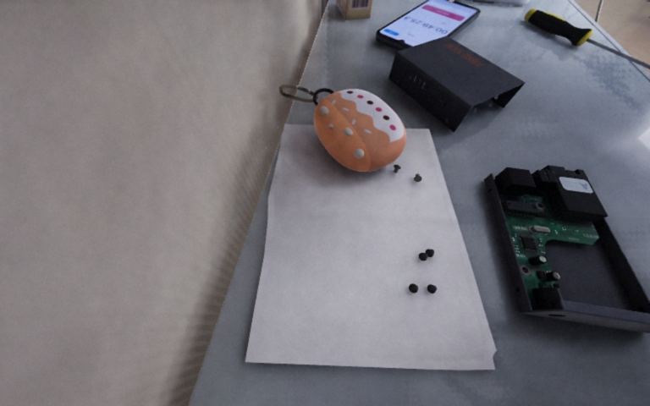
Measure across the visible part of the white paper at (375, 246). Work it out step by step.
Physical size ≈ 13.0 cm
Endpoints: (265, 242), (466, 250)
Apparent size = √((466 - 265)² + (250 - 242)²) = 201 px
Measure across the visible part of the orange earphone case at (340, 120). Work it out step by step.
Physical size ≈ 5.5 cm
Endpoints: (319, 138), (373, 94)
Apparent size = √((373 - 319)² + (138 - 94)²) = 70 px
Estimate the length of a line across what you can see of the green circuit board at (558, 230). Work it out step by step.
Physical size ≈ 6.5 cm
Endpoints: (512, 244), (607, 216)
Apparent size = √((607 - 512)² + (244 - 216)²) = 99 px
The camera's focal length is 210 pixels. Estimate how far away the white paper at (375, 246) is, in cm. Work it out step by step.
Depth = focal length · physical size / apparent size = 210 · 13.0 / 201 = 13.6 cm
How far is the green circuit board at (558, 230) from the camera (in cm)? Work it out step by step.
Depth = focal length · physical size / apparent size = 210 · 6.5 / 99 = 13.8 cm
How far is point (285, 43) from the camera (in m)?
0.219
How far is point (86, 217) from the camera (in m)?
0.065
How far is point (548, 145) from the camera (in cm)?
18.9
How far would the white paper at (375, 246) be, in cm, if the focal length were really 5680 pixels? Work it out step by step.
Depth = focal length · physical size / apparent size = 5680 · 13.0 / 201 = 367.4 cm
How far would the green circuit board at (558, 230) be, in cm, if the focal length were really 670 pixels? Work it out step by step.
Depth = focal length · physical size / apparent size = 670 · 6.5 / 99 = 44.0 cm
